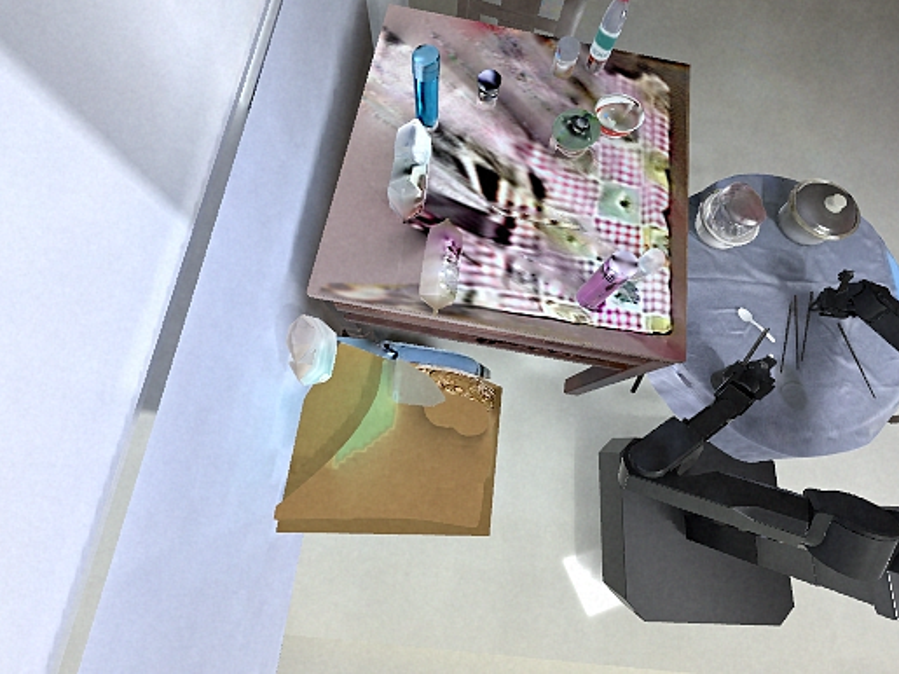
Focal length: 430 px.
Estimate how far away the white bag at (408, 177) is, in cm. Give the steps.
Real span ~ 26.6 cm
Endpoints: (402, 219), (418, 118)
Span in pixels = sqrt((418 - 402)**2 + (219 - 118)**2) = 102 px
Depth = focal length * real span / span in pixels = 430 * 26.6 / 102 = 112.1 cm
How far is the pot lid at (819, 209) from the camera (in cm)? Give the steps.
Real span ~ 18.3 cm
Endpoints: (796, 209), (854, 209)
Span in pixels = 854 - 796 = 58 px
Depth = focal length * real span / span in pixels = 430 * 18.3 / 58 = 135.7 cm
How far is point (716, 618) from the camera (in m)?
1.458
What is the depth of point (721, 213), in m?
1.293
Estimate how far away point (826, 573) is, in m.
0.987
